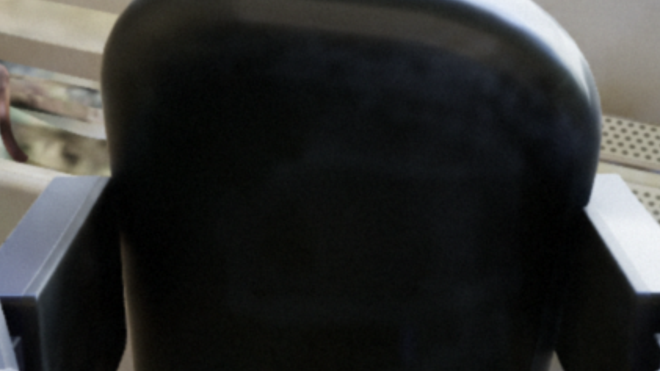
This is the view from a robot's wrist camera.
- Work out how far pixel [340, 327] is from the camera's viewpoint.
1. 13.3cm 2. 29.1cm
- 1
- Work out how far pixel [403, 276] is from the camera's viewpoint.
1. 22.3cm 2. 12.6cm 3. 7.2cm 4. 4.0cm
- 2
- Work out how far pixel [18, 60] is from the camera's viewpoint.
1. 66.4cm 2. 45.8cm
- 1
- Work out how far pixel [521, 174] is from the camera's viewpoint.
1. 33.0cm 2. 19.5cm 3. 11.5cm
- 3
